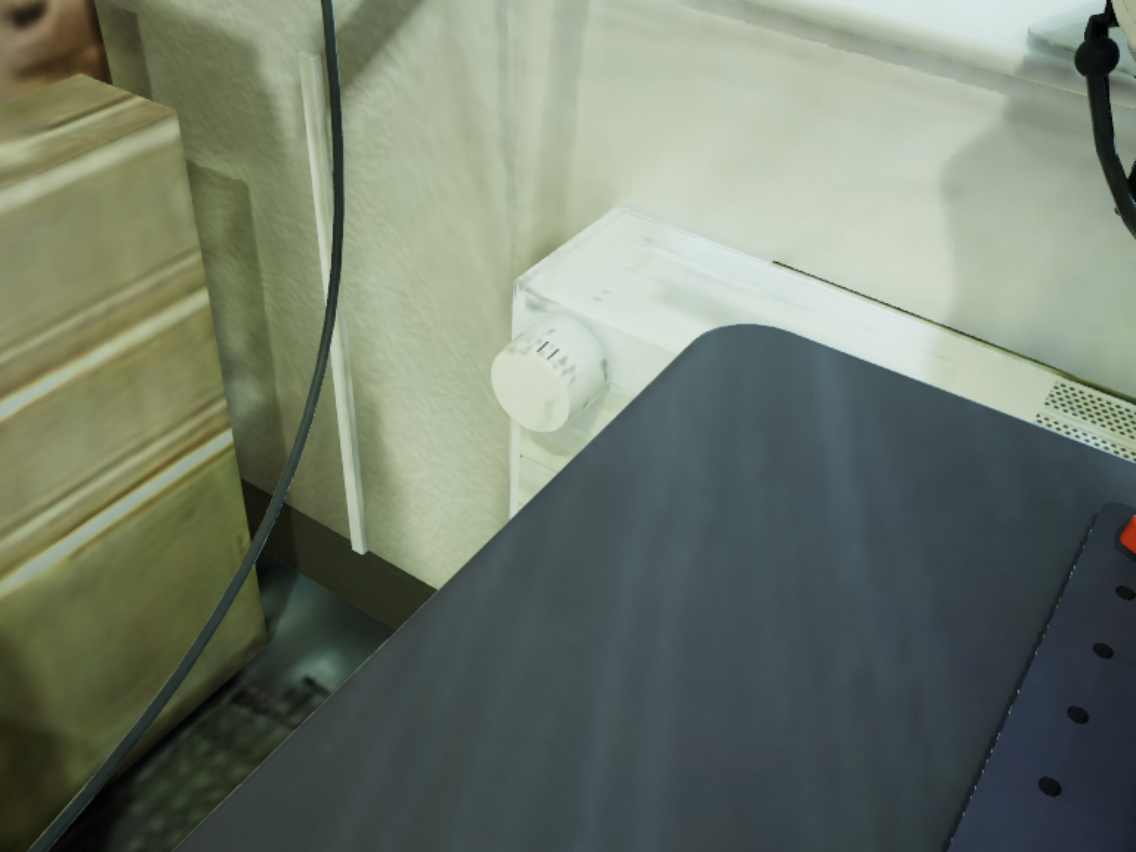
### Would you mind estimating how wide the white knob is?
Approx. 71 mm

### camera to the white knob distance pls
Approx. 649 mm

